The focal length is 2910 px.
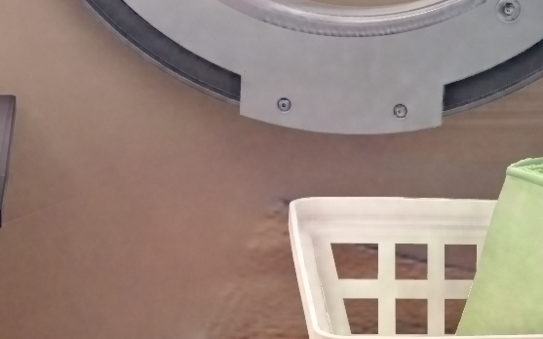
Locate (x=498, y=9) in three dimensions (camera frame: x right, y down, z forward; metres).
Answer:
(0.075, -0.053, 0.957)

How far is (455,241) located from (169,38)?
11.9cm

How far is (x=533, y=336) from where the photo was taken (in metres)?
0.84

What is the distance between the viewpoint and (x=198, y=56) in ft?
3.24

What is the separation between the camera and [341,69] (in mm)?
973

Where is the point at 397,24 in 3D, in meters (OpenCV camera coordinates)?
(0.042, -0.048, 0.965)

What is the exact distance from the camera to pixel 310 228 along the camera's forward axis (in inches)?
38.50

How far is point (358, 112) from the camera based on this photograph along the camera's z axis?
975 millimetres

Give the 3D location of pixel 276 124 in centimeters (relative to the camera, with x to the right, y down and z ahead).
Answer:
(0.2, -1.5, 98.2)

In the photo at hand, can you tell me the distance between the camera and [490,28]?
959 millimetres

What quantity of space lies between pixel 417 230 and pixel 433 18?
73mm

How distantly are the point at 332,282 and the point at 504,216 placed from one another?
0.11 meters

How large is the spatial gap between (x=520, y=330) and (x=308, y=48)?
0.460 feet

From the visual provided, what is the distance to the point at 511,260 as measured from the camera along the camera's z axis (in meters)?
0.88

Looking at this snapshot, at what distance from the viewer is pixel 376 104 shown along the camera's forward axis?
973 millimetres

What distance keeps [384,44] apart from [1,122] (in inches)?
5.19

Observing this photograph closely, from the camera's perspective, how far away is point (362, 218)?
98.3cm
